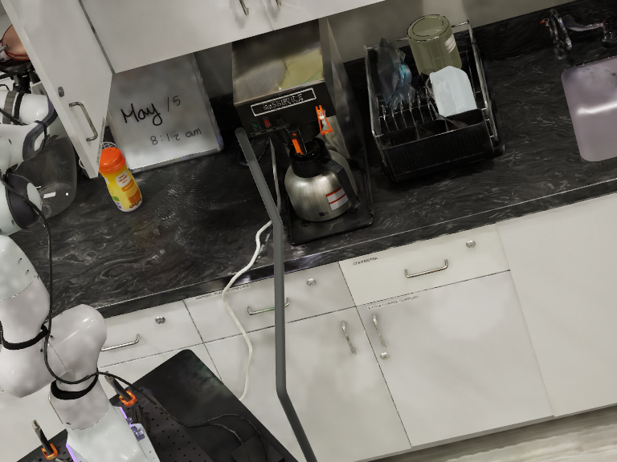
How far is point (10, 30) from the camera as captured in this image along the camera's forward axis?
4.053 metres

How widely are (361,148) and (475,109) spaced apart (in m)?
0.343

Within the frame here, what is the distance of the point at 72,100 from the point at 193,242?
65.5 cm

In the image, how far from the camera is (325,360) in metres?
4.252

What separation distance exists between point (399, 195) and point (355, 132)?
0.674 ft

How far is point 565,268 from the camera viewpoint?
13.352 feet

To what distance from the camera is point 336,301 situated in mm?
4118

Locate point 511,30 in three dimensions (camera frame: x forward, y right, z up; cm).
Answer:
(430.9, 52.6, 51.9)

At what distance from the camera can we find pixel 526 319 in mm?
4180

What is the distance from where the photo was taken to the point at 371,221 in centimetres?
400.9

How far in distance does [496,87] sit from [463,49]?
147 mm

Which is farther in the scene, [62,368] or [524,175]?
[524,175]

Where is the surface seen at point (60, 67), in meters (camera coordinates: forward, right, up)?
(3.614, -0.539, 0.355)

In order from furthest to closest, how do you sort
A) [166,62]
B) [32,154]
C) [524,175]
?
[166,62], [524,175], [32,154]

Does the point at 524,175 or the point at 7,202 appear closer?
the point at 7,202

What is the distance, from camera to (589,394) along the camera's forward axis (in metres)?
4.367

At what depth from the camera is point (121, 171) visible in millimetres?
4261
